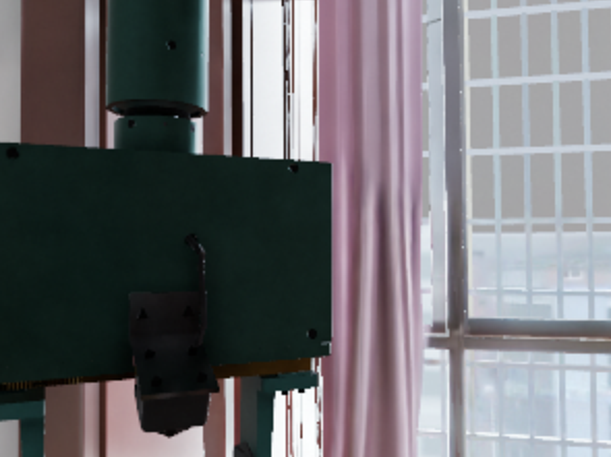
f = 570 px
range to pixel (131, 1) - 22.7cm.
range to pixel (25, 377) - 20.5cm.
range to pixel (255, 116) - 102.5cm.
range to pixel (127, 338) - 22.0cm.
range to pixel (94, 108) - 48.0cm.
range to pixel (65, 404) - 46.5cm.
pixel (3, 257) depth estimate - 20.2cm.
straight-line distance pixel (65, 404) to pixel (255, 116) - 66.7cm.
